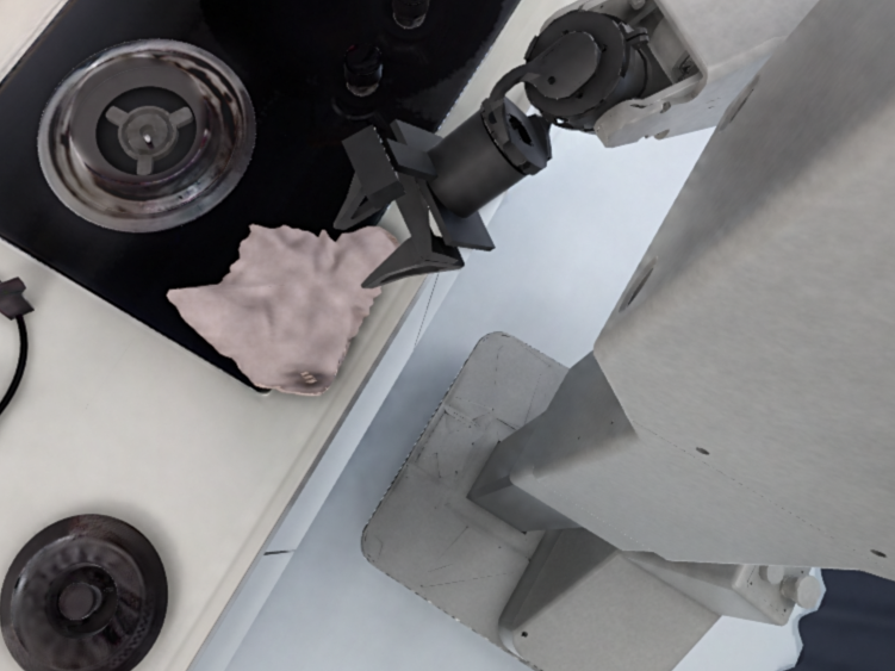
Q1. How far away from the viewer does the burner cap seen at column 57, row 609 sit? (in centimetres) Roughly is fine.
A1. About 59 cm.

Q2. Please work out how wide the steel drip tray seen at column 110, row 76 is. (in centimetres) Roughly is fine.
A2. About 21 cm.

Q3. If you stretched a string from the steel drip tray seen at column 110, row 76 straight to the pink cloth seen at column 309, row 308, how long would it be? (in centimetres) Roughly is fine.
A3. About 33 cm.

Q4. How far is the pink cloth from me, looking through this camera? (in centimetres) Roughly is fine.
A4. About 63 cm.

